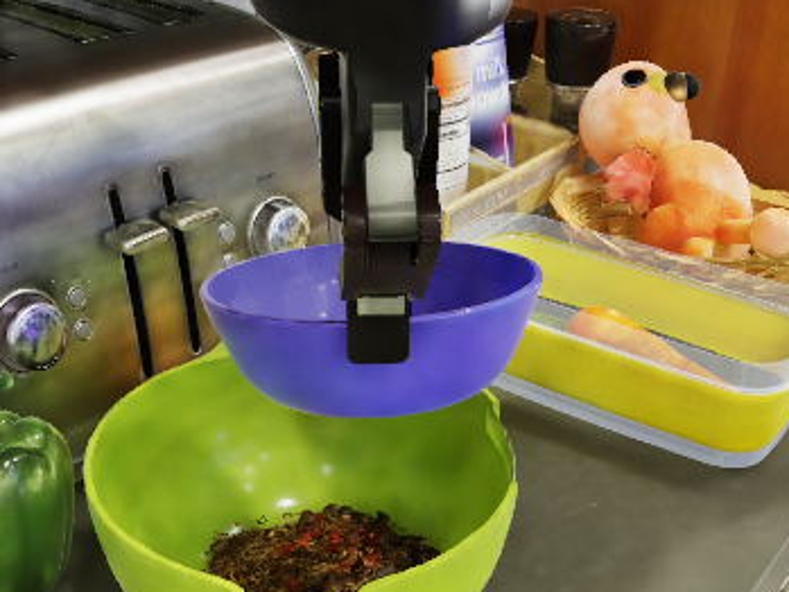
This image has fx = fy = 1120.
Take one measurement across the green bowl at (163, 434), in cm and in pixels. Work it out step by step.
Physical size ≈ 18.2 cm
Opposite edges: (83, 481), (499, 556)
Size in the image = √((499 - 83)² + (556 - 481)²) = 423 px
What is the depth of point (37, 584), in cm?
51.2
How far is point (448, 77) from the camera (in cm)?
75.0
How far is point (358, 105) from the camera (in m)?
0.30
